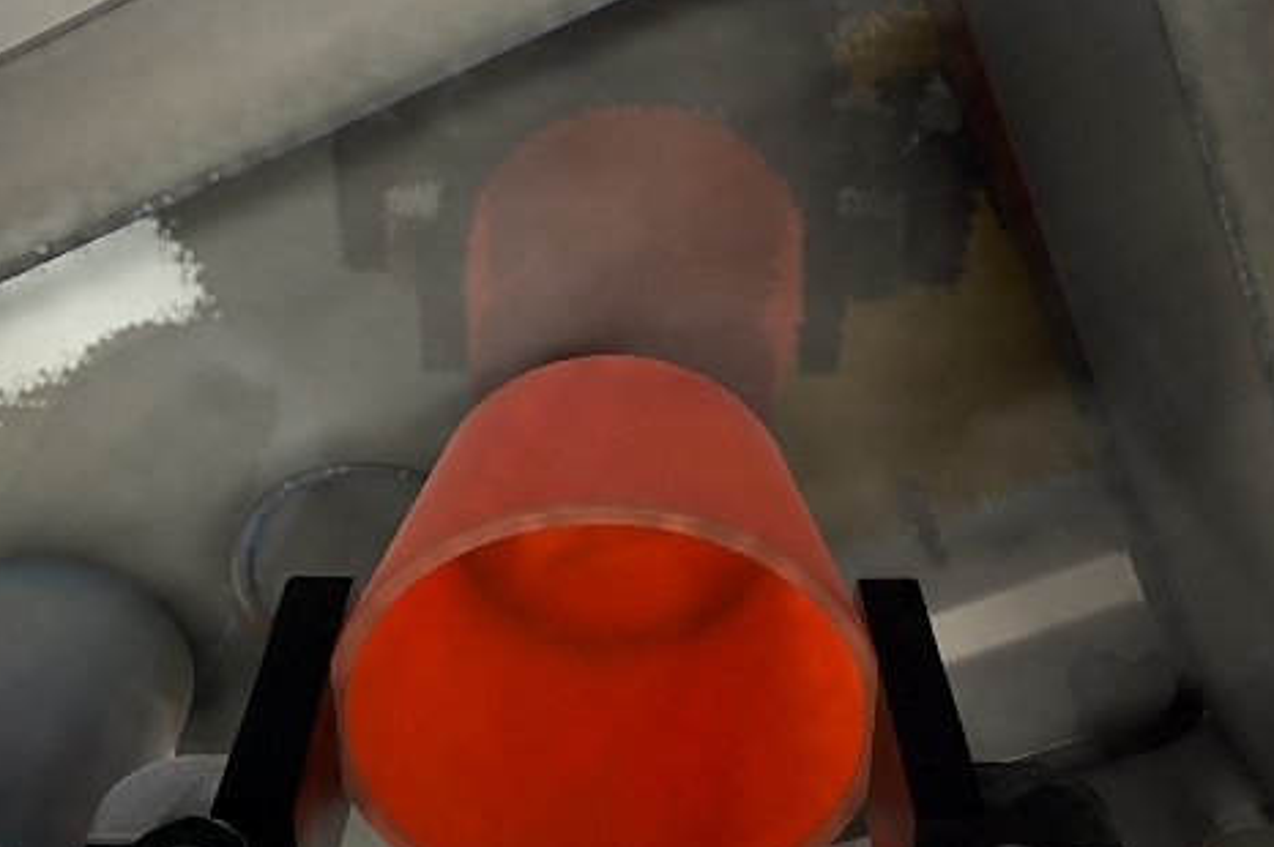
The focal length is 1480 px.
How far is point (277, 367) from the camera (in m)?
0.20
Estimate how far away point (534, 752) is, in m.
0.18
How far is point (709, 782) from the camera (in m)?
0.17
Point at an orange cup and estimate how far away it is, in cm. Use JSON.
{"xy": [621, 561], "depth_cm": 18.8}
